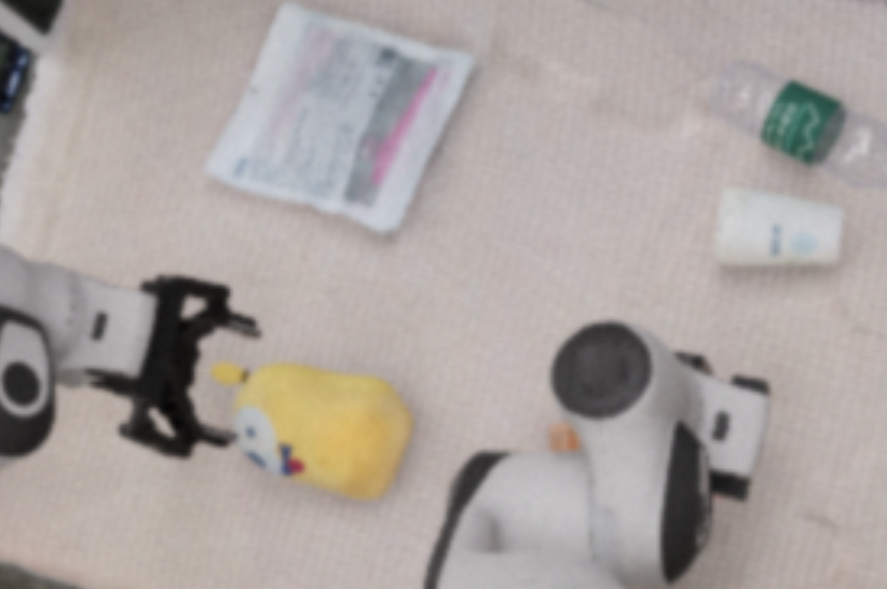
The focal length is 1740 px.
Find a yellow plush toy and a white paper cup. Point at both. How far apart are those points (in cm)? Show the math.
Yellow plush toy: pixel (318, 441), depth ≈ 155.5 cm
White paper cup: pixel (804, 221), depth ≈ 150.9 cm
Offset across the image ≈ 47.0 cm
Depth offset = 155.5 - 150.9 = 4.6 cm
Straight-line distance = √(offset across the image² + depth offset²) = √(47.0² + 4.6²) = 47.2 cm
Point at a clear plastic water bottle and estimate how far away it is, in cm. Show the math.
Location: (872, 150)
Opposite edges: (802, 161), (832, 97)
Span in the image = √((832 - 802)² + (161 - 97)²) = 71 px
True span ≈ 6.1 cm
Depth = focal length × true span / span in the image = 1740 × 6.1 / 71 = 149.5 cm
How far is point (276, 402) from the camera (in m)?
1.55
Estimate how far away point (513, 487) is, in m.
1.18
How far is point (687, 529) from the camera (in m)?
1.16
